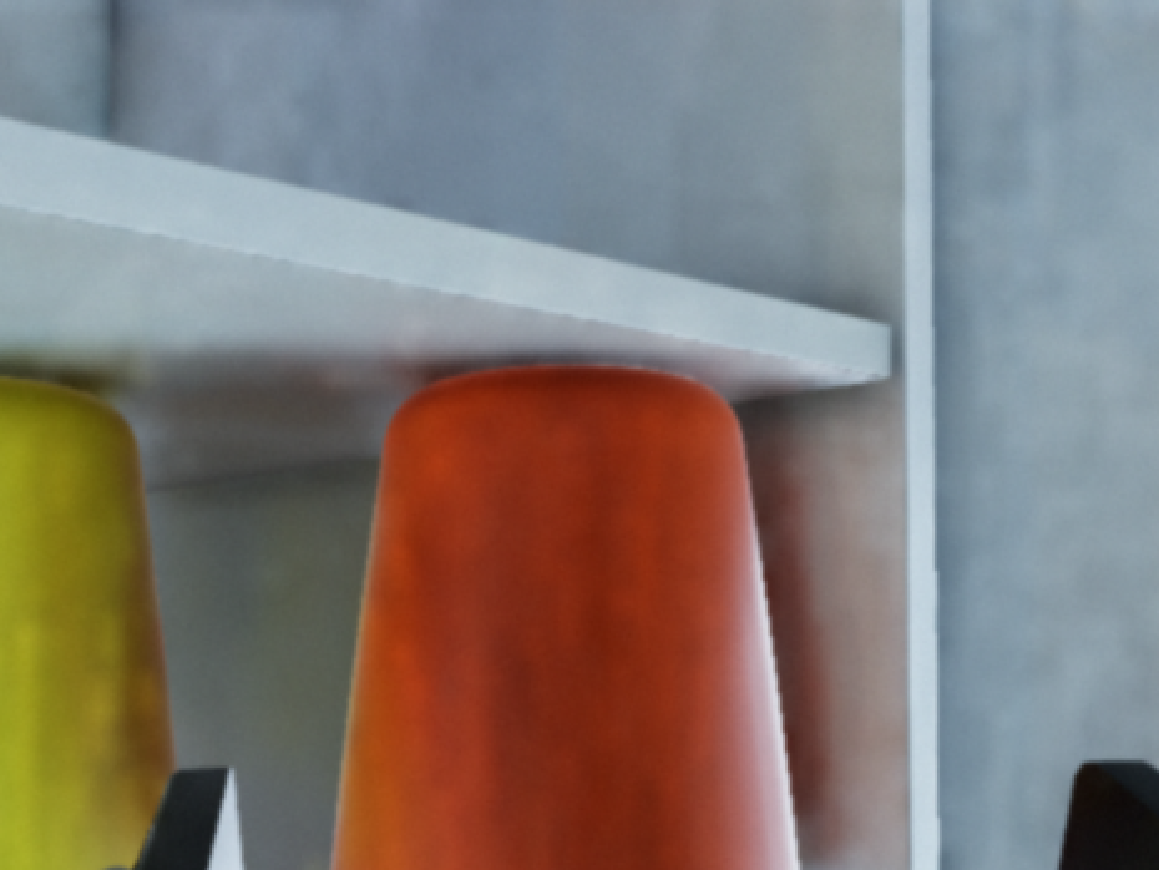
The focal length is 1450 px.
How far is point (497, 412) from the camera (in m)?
0.221
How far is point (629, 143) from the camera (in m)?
0.287
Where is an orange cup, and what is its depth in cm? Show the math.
Position in the image: (584, 589)
Opposite edges: (357, 643), (772, 643)
Size in pixels = 772 - 357 = 415 px
Actual size ≈ 6.5 cm
Depth = focal length × actual size / size in pixels = 1450 × 6.5 / 415 = 22.7 cm
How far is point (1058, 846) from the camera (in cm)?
24.8
